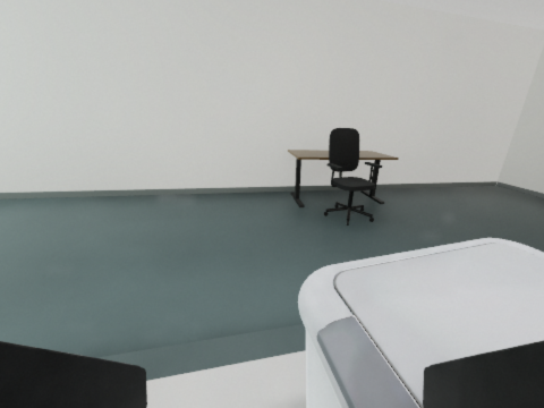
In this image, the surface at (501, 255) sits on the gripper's right.
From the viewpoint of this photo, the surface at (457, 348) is 4.6 inches away.
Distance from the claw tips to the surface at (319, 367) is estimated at 3.9 inches.
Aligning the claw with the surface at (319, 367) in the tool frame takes 0.6 inches to the right and 2.2 inches down.
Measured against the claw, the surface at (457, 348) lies right.
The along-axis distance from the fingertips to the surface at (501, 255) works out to 5.6 inches.
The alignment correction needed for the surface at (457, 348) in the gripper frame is 3.3 inches to the right and 1.0 inches down.
